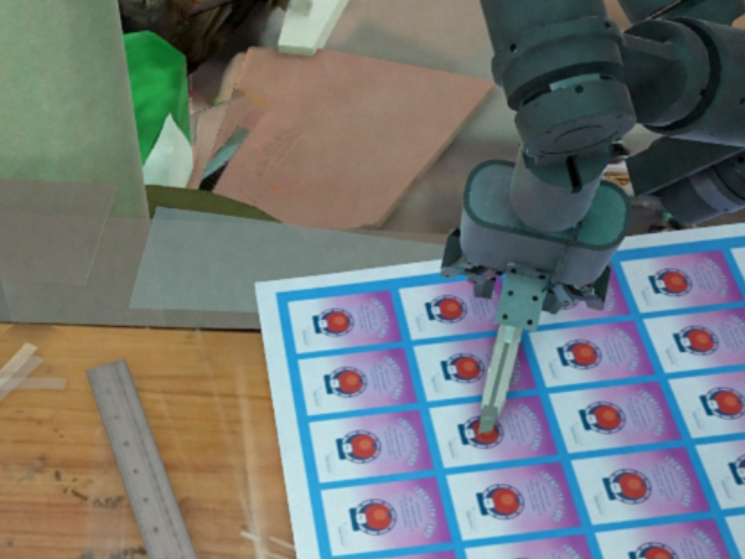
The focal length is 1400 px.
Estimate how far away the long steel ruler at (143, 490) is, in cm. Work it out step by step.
Physical span ≈ 3.1 cm
Opposite edges: (127, 497), (169, 481)
Span in pixels = √((169 - 127)² + (497 - 481)²) = 45 px
Distance from the camera = focal length × physical span / span in pixels = 1400 × 3.1 / 45 = 96.4 cm
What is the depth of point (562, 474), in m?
0.943
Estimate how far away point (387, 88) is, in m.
2.431
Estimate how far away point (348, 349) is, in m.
1.032
